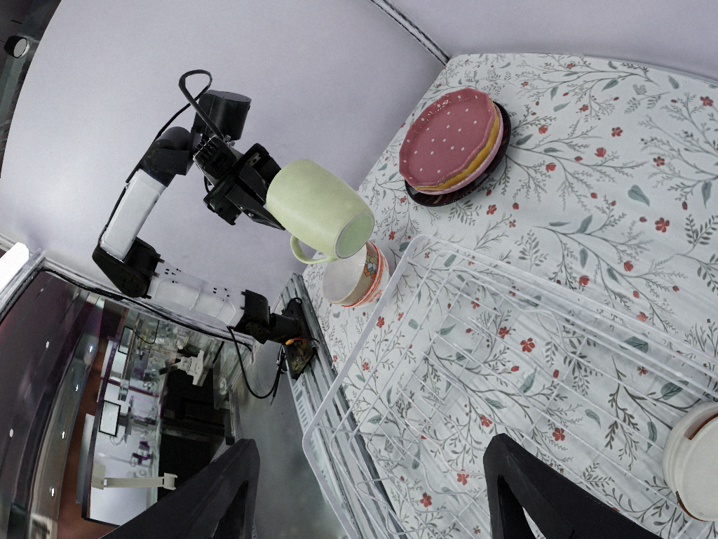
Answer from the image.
How far back from the lens is the light green mug at (324, 220)? No need to be exact.

Approximately 29 centimeters.

How far back from the lens is the spot at pixel (159, 519)? No need to be exact.

Approximately 4 centimeters.

How far back from the lens is the pink plate at (466, 180)? No need to be exact.

Approximately 41 centimeters.

How far back from the lens is the white wire dish rack at (329, 396)? No need to be exact.

Approximately 35 centimeters.

How far back from the lens is the red scalloped plate at (460, 140)? No need to be exact.

Approximately 43 centimeters.

